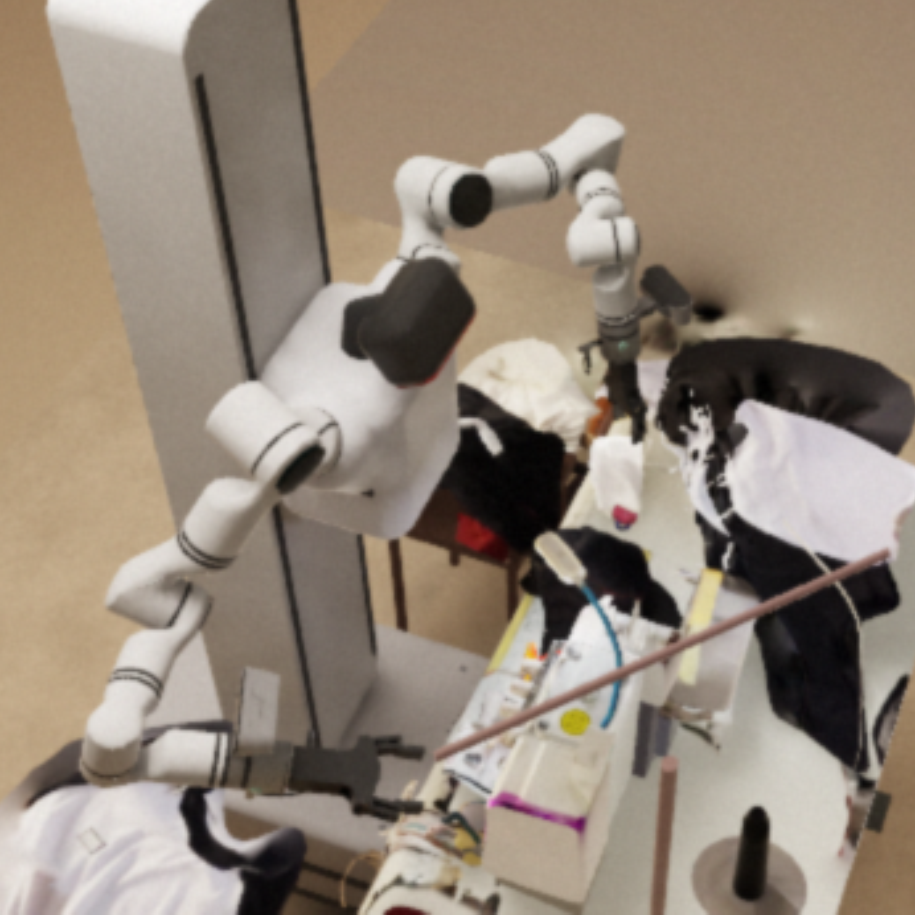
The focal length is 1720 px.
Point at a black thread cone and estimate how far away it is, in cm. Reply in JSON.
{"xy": [755, 868], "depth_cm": 186.8}
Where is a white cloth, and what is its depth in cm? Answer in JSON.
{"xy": [617, 466], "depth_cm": 249.3}
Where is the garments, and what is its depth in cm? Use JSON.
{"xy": [773, 461], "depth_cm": 226.1}
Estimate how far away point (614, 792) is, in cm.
209.3
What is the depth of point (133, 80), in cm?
172.7
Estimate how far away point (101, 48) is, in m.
1.710
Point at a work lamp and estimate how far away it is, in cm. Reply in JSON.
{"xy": [564, 567], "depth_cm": 202.1}
